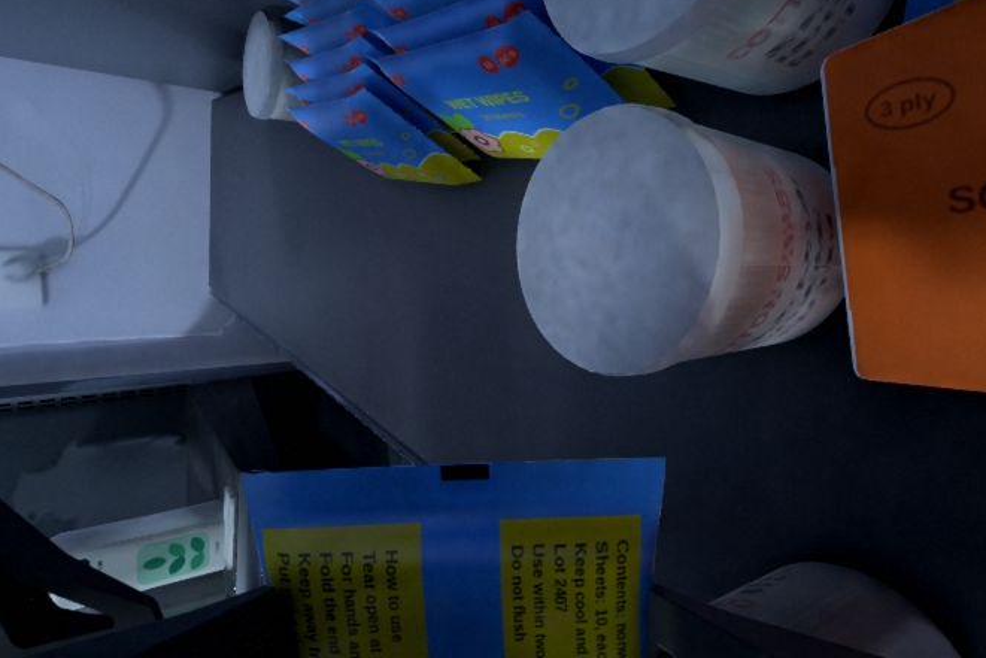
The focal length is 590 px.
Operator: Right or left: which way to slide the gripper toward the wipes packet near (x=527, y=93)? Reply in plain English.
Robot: I'd say right.
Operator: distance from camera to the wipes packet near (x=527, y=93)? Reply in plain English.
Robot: Roughly 22.8 centimeters from the viewpoint.
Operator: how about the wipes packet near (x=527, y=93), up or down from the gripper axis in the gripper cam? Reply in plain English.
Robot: Move the hand up.
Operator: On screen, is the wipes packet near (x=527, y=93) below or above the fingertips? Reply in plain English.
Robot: The wipes packet near (x=527, y=93) appears above the fingertips in the photo.
